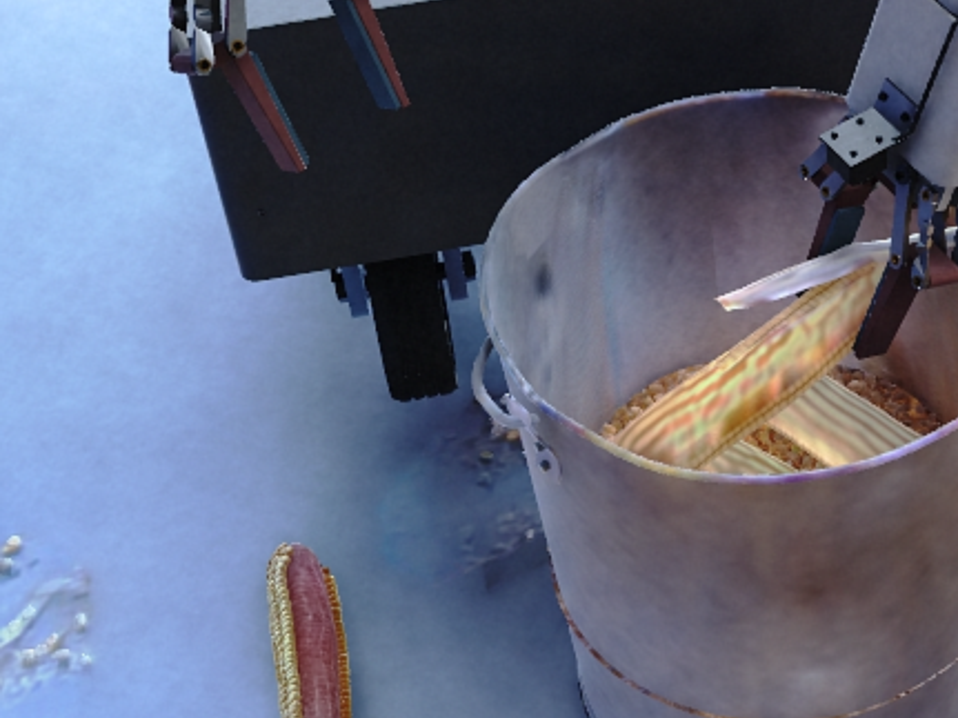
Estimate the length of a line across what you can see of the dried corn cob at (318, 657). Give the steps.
True size ≈ 4.6 cm
Opposite edges: (276, 662), (348, 655)
Size in pixels = √((348 - 276)² + (662 - 655)²) = 72 px
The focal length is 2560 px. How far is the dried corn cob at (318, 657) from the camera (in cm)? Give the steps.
Distance from the camera = focal length · true size / size in pixels = 2560 · 4.6 / 72 = 163.6 cm
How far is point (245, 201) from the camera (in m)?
1.53
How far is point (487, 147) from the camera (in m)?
1.54
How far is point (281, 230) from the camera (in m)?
1.55
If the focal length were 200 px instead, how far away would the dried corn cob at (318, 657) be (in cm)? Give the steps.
Distance from the camera = focal length · true size / size in pixels = 200 · 4.6 / 72 = 12.8 cm
